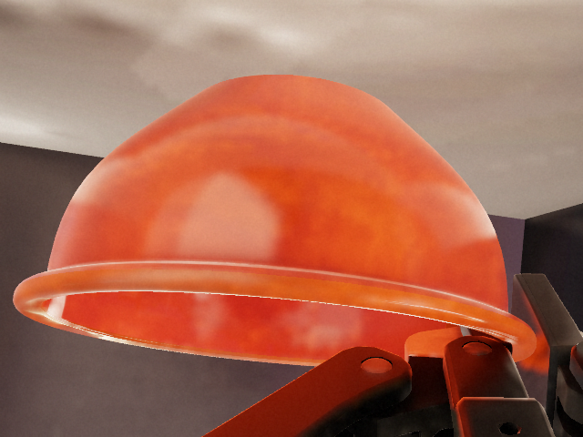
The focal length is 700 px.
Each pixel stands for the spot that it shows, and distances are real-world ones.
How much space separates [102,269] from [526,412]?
0.218 ft

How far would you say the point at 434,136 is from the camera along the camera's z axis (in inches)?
8.70

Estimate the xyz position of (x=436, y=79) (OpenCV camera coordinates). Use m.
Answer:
(0.036, -0.034, 0.171)

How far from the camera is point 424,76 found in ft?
0.557

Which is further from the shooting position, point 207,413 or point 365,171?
point 207,413

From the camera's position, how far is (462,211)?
12.7cm

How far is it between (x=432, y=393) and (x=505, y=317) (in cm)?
1.8

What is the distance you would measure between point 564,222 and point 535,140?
110 mm

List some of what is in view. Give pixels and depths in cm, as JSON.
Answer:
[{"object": "red bowl", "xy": [364, 250], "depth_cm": 11.2}]

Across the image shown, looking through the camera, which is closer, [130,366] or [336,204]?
[336,204]

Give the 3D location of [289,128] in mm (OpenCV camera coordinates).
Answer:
(0, -16, 122)

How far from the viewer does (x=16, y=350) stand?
0.319 meters

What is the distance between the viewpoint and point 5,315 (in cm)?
32.0

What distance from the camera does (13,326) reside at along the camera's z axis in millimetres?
320

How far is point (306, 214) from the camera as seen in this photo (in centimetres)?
11.2

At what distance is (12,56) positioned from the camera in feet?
0.648

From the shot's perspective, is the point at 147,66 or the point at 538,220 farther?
the point at 538,220
